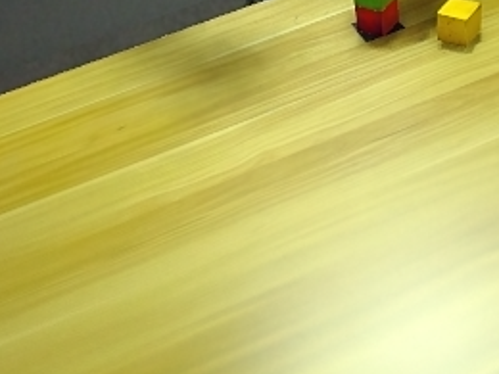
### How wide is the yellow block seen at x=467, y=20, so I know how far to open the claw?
5.6 centimeters

